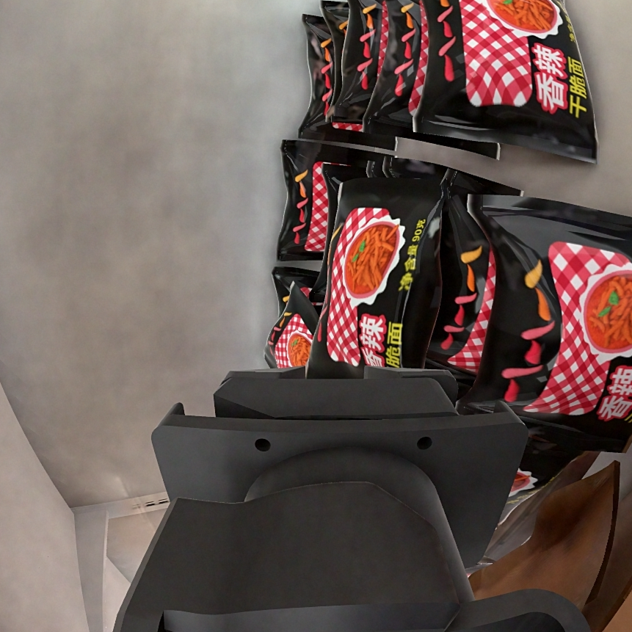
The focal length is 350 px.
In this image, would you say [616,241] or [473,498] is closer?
[473,498]

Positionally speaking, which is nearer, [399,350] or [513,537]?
[399,350]

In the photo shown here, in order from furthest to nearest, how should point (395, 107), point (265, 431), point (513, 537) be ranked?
point (513, 537) → point (395, 107) → point (265, 431)

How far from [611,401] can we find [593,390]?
0.02m

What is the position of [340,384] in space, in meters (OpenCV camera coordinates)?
(0.007, 0.020, 0.104)

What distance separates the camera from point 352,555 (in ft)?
0.14

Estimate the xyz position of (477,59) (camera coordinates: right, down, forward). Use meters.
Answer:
(0.104, -0.169, 0.171)

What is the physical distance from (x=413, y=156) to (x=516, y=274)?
224 mm

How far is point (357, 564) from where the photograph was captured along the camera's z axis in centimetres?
4.1

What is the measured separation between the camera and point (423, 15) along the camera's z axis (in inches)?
7.53

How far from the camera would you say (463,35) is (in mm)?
169

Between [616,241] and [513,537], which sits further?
[513,537]

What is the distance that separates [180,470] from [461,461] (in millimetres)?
76

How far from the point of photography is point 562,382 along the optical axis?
0.16 m

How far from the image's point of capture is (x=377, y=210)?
224mm

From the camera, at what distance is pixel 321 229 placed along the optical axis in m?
0.37

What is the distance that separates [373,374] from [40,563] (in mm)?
445

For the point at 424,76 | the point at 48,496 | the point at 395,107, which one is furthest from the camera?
the point at 48,496

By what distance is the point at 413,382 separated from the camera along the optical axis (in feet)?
0.34

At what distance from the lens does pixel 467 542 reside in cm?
9.1

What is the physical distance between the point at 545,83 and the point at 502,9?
0.06 meters

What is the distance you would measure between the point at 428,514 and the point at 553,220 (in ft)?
0.60

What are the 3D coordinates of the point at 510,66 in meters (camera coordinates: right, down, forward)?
(0.125, -0.165, 0.165)
